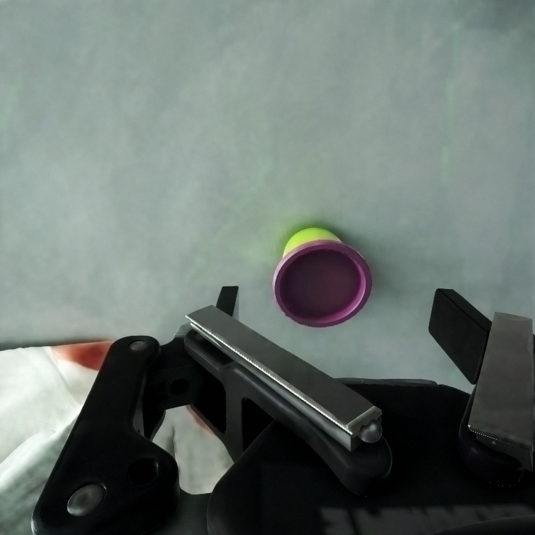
Question: Looking at this wrist-camera photo, should the end effector go up or down to be pointed right at the spot at pixel (249, 219)?
Answer: Up.

Question: Looking at this wrist-camera photo, should the end effector go up or down to be pointed right at the spot at pixel (307, 102)?
Answer: Up.

Question: What's the lateral misalignment of the spot at pixel (333, 264) relative to the jaws?
Answer: 5 millimeters to the right.

Question: Would a 40 millimeters advance of the TCP along its approach vector fall short of the spot at pixel (333, 264)? Return a boolean.
Answer: False

Question: Please estimate how far the spot at pixel (307, 102) lies ahead of the gripper tips along its pointing axis.
Answer: 69 millimeters.

Question: Sideways, where's the spot at pixel (249, 219) compared to the fingertips?
Answer: 39 millimeters to the left.

Question: Moving forward 200 millimeters along where it's aimed, does the hand stay short of the spot at pixel (249, 219)? Return a boolean.
Answer: False

